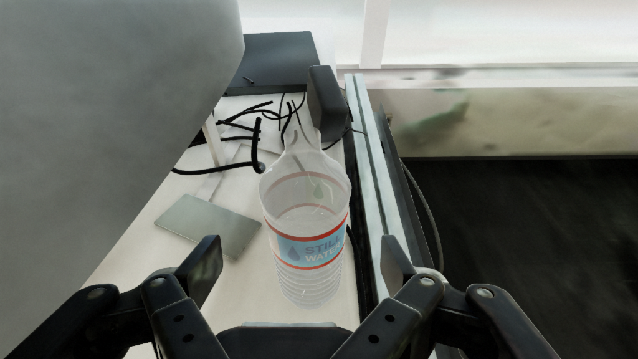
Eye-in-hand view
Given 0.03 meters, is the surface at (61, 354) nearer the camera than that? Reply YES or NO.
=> NO
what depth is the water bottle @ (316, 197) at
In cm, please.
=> 17.3 centimeters
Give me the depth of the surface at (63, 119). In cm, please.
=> 16.6 centimeters
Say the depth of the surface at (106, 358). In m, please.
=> 0.097 meters
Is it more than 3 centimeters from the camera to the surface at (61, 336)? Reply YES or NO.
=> YES
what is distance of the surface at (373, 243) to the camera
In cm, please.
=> 48.7 centimeters
